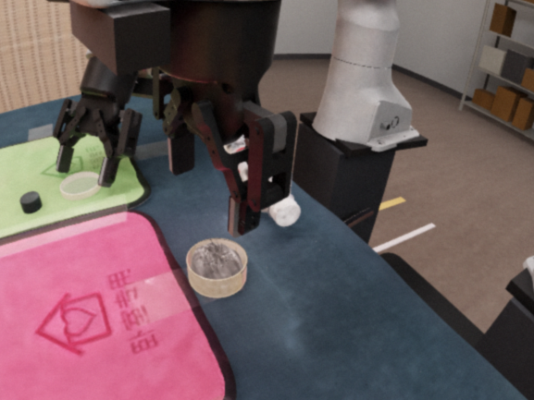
**Teleop here, how wide is the translucent round container at [223, 257] so I can set the jaws?**
2.2 in

**Give me the range from the camera to the translucent round container at [223, 257].**
13.1 in

